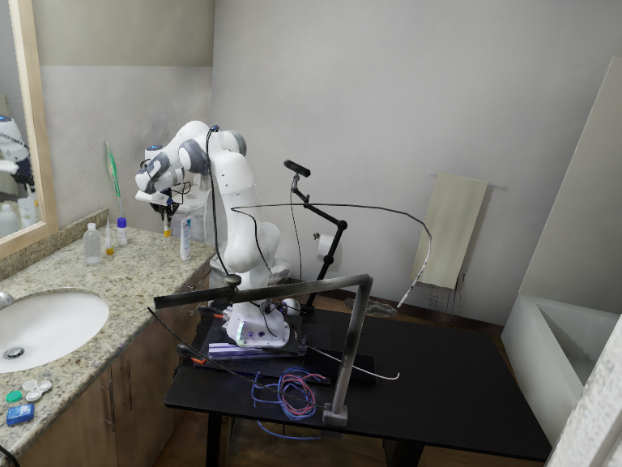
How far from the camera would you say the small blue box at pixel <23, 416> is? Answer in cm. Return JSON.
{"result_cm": 94}

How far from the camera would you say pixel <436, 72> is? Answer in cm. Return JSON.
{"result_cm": 247}

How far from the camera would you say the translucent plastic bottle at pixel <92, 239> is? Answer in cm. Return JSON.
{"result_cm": 156}

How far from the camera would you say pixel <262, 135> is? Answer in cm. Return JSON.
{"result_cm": 283}

